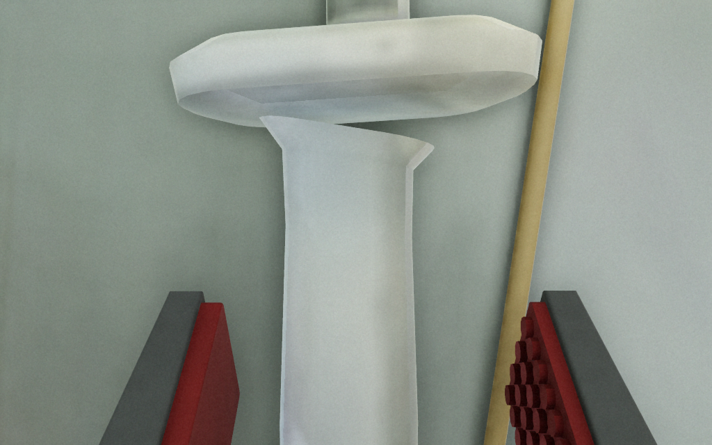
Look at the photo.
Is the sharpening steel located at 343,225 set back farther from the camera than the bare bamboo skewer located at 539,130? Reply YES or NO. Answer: NO.
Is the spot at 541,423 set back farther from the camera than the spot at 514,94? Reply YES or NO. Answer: NO.
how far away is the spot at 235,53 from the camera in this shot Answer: About 90 mm.
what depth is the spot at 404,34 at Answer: About 89 mm.
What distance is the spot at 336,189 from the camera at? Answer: About 89 mm.
